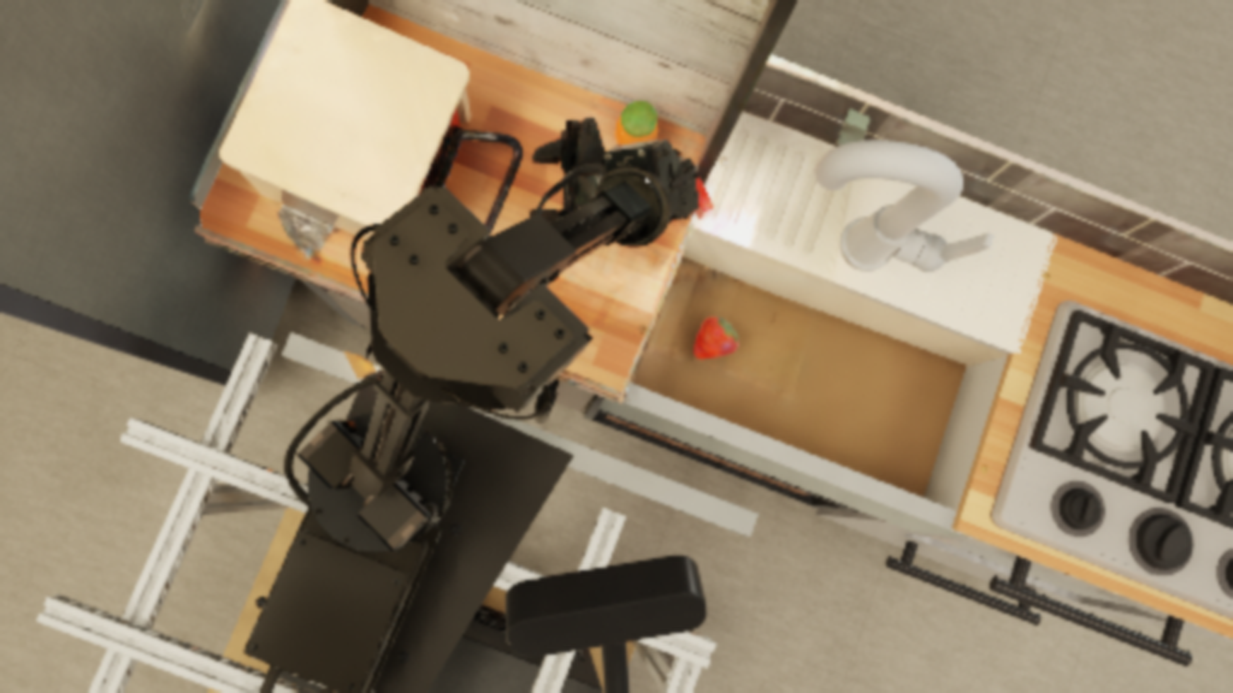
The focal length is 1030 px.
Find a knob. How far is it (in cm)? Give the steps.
Position in the image: (1166, 547)
Endpoints: (1164, 514), (1164, 570)
Span in pixels = 570 - 514 = 56 px
Actual span ≈ 4.7 cm
Depth = focal length * actual span / span in pixels = 1030 * 4.7 / 56 = 86.4 cm
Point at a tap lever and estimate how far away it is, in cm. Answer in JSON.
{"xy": [962, 249], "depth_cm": 83.9}
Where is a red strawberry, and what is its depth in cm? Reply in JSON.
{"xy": [721, 330], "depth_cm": 97.2}
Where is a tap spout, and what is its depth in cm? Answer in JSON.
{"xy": [947, 179], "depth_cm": 71.3}
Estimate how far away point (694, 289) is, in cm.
102.0
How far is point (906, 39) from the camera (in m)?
1.530
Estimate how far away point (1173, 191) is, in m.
1.530
